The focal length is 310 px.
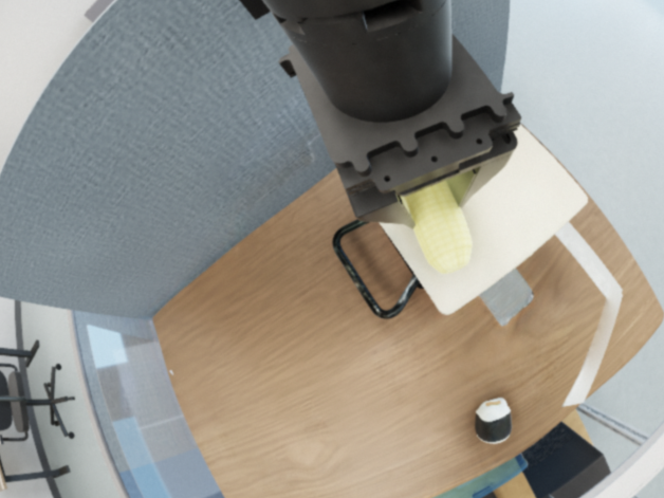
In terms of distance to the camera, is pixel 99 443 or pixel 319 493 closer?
pixel 319 493

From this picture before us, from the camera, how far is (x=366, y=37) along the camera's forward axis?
6.6cm

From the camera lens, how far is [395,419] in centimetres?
27.8

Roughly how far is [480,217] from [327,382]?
230 millimetres

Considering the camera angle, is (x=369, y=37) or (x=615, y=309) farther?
(x=615, y=309)

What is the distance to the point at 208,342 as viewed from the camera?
37.7cm

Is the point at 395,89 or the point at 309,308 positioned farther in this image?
the point at 309,308

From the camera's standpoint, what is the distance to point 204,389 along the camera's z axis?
1.186 feet

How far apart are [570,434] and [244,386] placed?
2.444 feet

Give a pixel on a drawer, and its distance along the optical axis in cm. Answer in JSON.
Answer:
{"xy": [388, 313], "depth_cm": 26.7}

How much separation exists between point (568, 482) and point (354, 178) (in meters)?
0.69

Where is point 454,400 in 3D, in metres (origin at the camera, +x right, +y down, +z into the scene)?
(0.123, 0.151, 0.264)

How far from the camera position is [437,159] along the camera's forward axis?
0.11m

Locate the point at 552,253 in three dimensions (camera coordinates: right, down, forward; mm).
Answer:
(232, 4, 263)

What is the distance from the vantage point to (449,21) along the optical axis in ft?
0.24

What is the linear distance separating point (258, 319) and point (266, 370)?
2.49 inches

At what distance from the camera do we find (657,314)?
19.6 cm

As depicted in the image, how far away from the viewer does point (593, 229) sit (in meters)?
0.25
